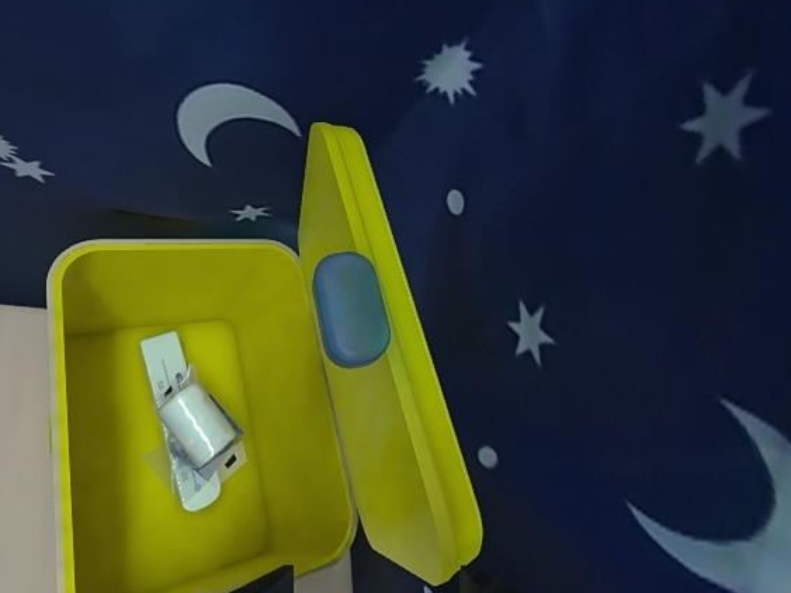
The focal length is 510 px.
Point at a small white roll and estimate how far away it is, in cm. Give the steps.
Pixel: (193, 426)
Endpoints: (169, 382), (235, 469)
Span in the image = sqrt((235 - 169)^2 + (469 - 382)^2) = 109 px
Real span ≈ 8.3 cm
Distance = focal length * real span / span in the image = 510 * 8.3 / 109 = 38.8 cm
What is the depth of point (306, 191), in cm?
30.6
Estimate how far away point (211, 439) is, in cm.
37.0
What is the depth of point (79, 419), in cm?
37.9
